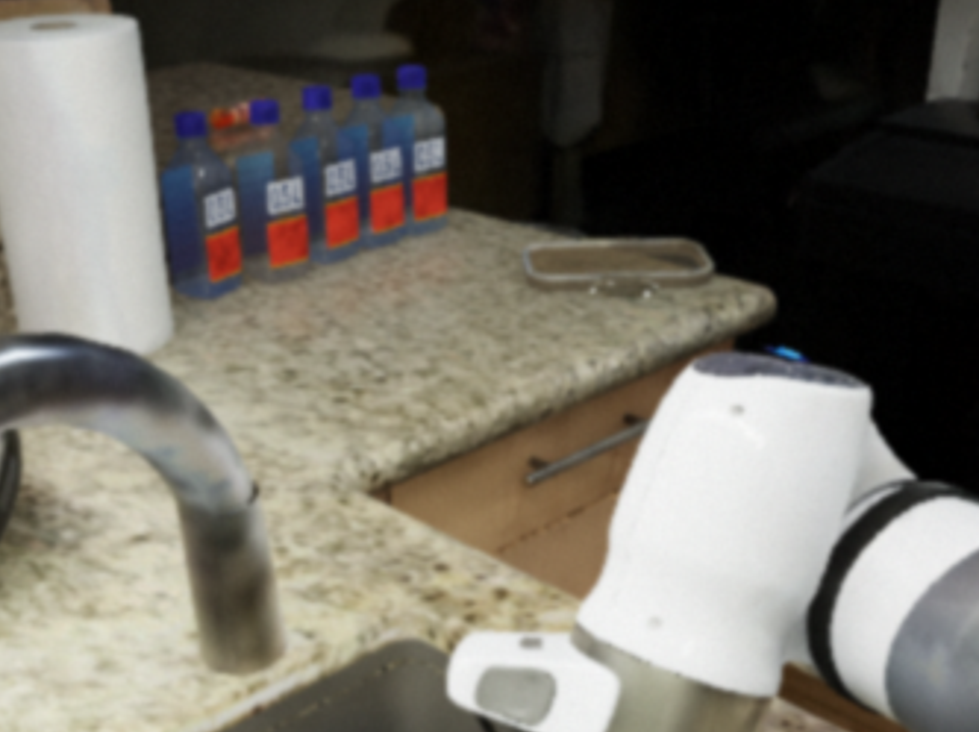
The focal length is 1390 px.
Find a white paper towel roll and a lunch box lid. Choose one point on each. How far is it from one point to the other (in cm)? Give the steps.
White paper towel roll: at (69, 274), depth: about 122.3 cm
Lunch box lid: at (568, 274), depth: about 138.4 cm
Offset across the image: about 45.9 cm
Depth offset = 138.4 - 122.3 = 16.1 cm
Distance = sqrt(offset across the image^2 + depth offset^2) = sqrt(45.9^2 + 16.1^2) = 48.6 cm
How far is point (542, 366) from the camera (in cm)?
122.4
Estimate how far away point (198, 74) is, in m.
1.86
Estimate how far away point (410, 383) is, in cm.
120.0
